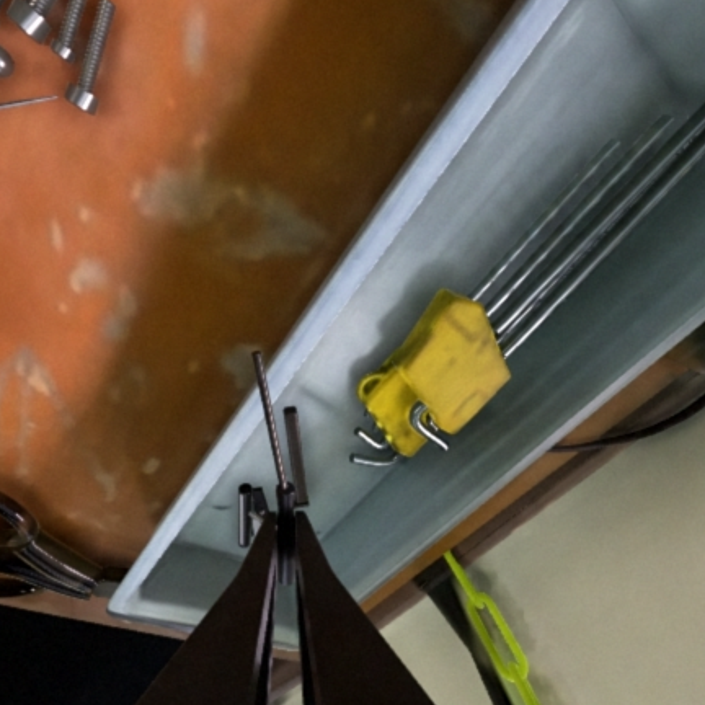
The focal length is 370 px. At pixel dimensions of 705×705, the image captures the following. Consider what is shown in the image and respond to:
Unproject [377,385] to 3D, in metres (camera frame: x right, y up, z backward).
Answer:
(0.008, -0.017, -0.175)

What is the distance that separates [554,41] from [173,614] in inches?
11.41

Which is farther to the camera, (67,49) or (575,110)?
(575,110)

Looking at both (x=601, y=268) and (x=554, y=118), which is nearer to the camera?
(x=554, y=118)

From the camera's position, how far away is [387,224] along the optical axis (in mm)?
109

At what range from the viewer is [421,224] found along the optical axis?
156mm

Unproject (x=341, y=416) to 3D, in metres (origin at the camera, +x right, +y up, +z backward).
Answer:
(-0.009, -0.034, -0.191)

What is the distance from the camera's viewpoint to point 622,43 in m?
0.148

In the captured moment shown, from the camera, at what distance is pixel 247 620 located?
6.7 cm

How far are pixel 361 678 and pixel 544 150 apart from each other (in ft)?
0.565

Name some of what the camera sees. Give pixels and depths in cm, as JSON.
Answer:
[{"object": "short silver bolt", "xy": [38, 31], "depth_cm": 9.5}]

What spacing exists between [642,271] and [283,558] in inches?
6.91

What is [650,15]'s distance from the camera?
14.0cm

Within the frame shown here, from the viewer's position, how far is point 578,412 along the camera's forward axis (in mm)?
165

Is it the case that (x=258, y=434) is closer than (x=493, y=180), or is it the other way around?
(x=493, y=180)

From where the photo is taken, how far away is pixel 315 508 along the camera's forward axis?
21.9 cm

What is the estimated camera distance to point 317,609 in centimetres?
7.3

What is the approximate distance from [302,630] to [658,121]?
0.624 feet
